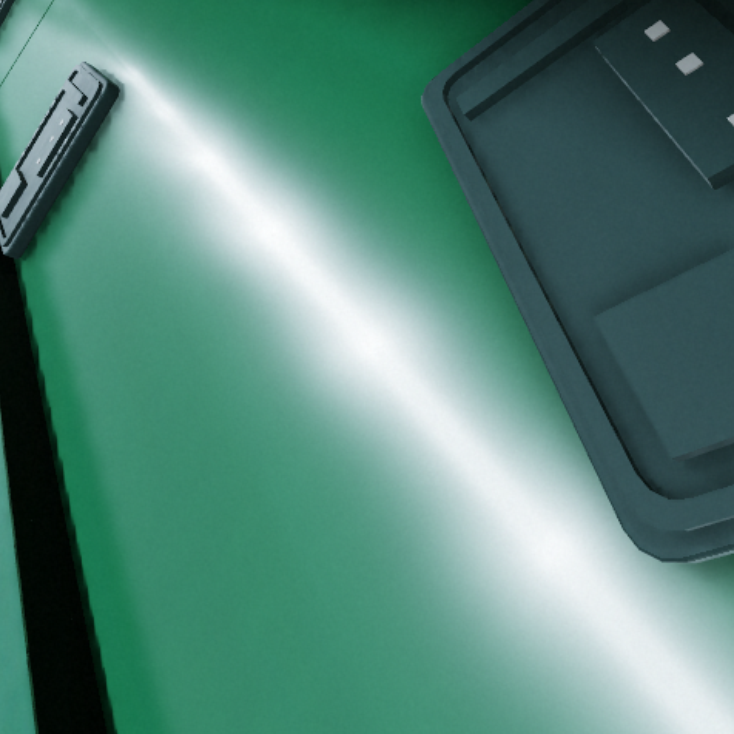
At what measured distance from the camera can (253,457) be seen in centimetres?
10.4

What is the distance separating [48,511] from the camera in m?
0.133

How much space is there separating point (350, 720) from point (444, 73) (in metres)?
0.086

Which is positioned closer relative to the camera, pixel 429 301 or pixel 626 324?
pixel 626 324

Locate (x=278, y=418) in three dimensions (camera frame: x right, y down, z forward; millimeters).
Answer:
(-15, 7, 103)

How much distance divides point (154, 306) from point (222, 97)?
0.178 feet

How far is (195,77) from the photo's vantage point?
0.147m

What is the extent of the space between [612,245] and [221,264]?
0.255 ft

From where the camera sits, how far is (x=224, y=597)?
0.102 meters

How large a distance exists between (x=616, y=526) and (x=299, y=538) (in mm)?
43

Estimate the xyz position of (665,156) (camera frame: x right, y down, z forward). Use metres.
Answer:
(0.032, -0.024, 0.067)

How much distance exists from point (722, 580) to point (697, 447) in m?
0.013

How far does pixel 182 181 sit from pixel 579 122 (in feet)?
0.322

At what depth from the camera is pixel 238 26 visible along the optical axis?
0.457 feet

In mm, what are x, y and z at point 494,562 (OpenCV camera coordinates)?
(13, 20, 79)

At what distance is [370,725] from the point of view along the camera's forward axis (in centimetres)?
8.4

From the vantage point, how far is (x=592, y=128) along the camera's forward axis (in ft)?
0.237

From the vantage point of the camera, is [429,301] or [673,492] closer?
[673,492]

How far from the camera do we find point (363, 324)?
0.096m

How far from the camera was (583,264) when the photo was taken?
0.232 ft
